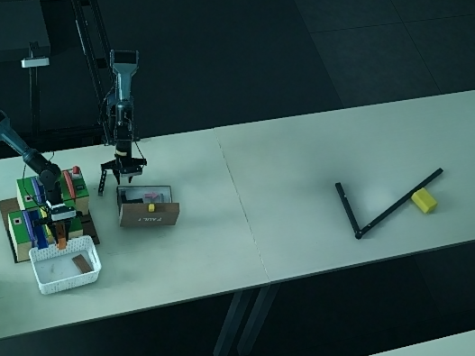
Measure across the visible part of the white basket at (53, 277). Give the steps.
Physical size ~ 22.0 cm
Edges: (35, 272), (97, 255)
Size in pixels = sqrt((97 - 35)**2 + (272 - 255)**2) = 64 px
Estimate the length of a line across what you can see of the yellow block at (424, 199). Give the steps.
Physical size ~ 9.4 cm
Edges: (416, 191), (433, 209)
Size in pixels = sqrt((433 - 416)**2 + (209 - 191)**2) = 25 px
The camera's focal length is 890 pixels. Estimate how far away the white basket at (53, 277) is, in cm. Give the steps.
Depth = focal length * physical size / size in pixels = 890 * 22.0 / 64 = 305.9 cm
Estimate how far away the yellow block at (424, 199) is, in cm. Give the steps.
Depth = focal length * physical size / size in pixels = 890 * 9.4 / 25 = 334.6 cm
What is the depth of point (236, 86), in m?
4.698
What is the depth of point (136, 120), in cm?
445.5
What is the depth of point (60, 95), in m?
3.521
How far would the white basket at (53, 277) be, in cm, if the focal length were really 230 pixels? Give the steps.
Depth = focal length * physical size / size in pixels = 230 * 22.0 / 64 = 79.1 cm
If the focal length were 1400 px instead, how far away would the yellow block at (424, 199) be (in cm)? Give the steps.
Depth = focal length * physical size / size in pixels = 1400 * 9.4 / 25 = 526.4 cm
